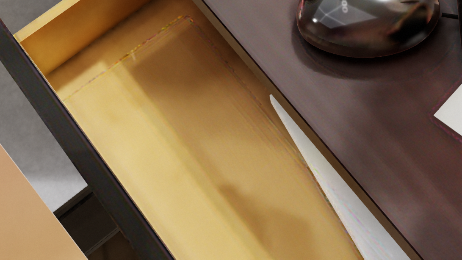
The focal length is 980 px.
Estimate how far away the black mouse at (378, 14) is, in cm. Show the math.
True size ≈ 9.2 cm
Edge pixels: (296, 14), (439, 14)
Size in the image = 439 - 296 = 143 px
Distance from the camera = focal length * true size / size in the image = 980 * 9.2 / 143 = 63.0 cm
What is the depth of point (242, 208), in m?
0.72
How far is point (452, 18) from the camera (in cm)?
64.6
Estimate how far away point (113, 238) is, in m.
1.39
